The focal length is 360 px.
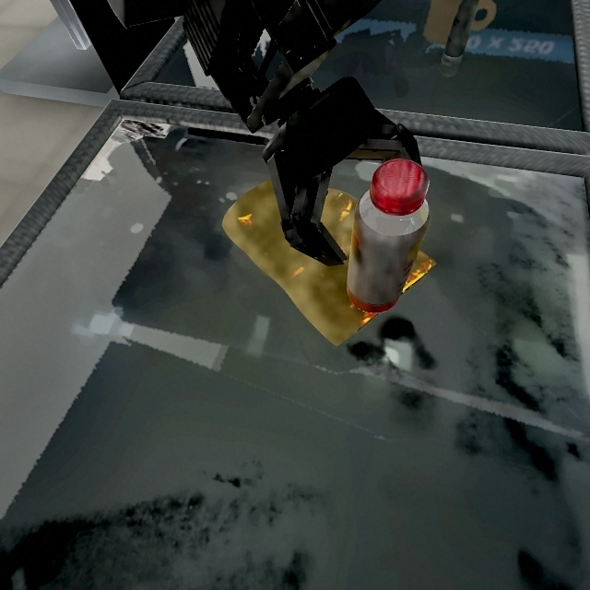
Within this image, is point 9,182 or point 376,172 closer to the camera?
point 376,172

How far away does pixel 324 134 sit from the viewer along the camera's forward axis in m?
0.263

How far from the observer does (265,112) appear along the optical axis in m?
0.283

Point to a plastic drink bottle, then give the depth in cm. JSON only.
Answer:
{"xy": [373, 277], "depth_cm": 33.3}

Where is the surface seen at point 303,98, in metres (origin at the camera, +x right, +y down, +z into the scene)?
(0.007, -0.146, 0.264)

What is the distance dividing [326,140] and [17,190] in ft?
6.051

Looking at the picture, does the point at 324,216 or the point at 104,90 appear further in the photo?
the point at 104,90

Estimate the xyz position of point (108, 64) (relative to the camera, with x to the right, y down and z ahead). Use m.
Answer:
(-0.497, -0.612, 0.945)

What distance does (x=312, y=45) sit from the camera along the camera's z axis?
0.740 feet

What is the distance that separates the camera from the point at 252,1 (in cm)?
21.9

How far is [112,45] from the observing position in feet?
2.927

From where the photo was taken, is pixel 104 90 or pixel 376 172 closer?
pixel 376 172

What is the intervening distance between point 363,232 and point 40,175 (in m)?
1.853

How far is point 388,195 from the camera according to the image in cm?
25.3

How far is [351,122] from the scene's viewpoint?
10.73 inches

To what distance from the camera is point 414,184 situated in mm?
254

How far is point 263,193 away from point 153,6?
0.253m

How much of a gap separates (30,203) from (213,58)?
65.43 inches
